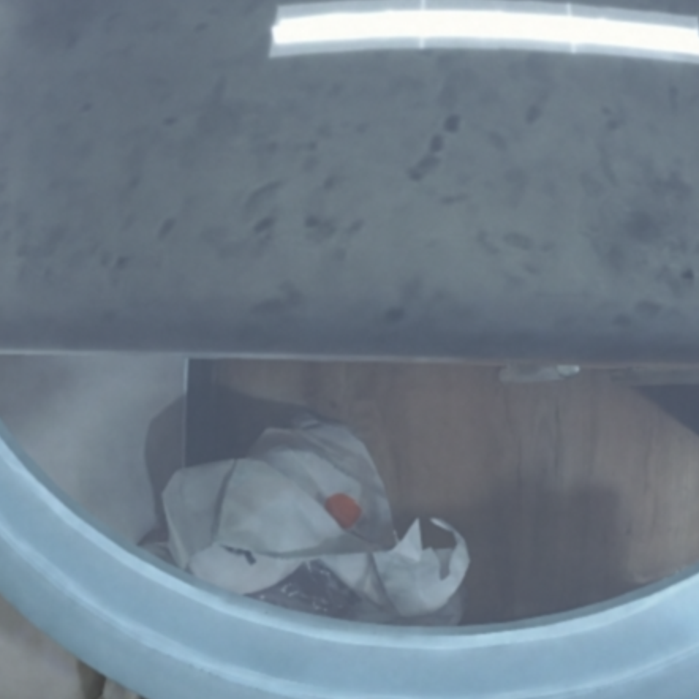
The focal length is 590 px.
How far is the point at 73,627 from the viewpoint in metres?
0.057

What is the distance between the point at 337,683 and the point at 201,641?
0.015 meters

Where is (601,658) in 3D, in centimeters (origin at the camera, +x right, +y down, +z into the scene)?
(2.5, 3.1, 5.0)

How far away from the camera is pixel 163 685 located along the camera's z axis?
0.183 feet

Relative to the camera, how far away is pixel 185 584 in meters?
0.057

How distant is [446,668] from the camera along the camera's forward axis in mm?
52

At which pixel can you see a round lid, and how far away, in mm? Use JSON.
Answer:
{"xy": [193, 347], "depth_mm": 59}

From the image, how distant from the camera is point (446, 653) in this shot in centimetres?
5.2

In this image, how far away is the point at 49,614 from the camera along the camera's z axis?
0.058 m

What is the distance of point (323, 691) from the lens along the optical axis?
0.053 m

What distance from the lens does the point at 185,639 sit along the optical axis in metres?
0.055

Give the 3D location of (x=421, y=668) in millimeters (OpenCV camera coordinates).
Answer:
(6, 31, 52)
